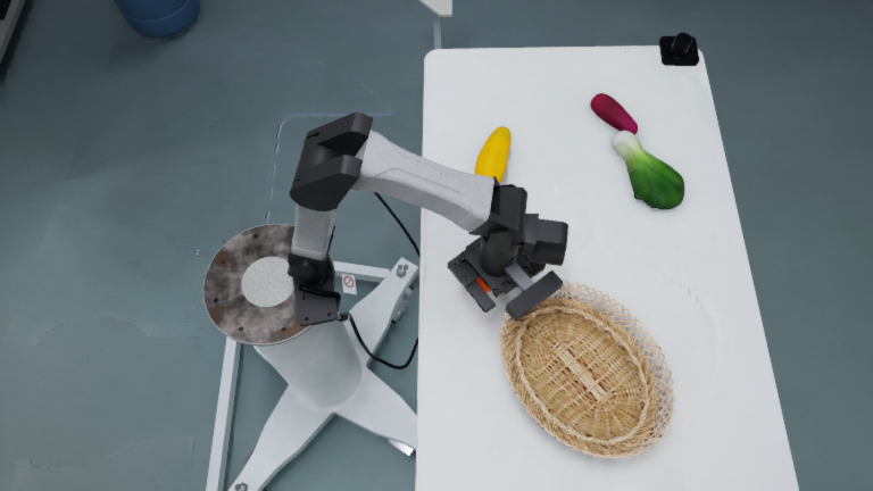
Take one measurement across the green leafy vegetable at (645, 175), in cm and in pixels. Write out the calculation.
Actual size ≈ 17.3 cm
Opposite edges: (611, 146), (679, 204)
Size in the image = √((679 − 611)² + (204 − 146)²) = 89 px
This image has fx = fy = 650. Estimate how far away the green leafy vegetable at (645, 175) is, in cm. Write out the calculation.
Distance = focal length × actual size ÷ size in the image = 650 × 17.3 ÷ 89 = 126.3 cm
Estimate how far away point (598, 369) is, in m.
1.091
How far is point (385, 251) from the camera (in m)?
2.046
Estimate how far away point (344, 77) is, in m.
2.354
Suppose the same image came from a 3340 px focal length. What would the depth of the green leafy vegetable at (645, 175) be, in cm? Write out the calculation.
Distance = focal length × actual size ÷ size in the image = 3340 × 17.3 ÷ 89 = 649.2 cm
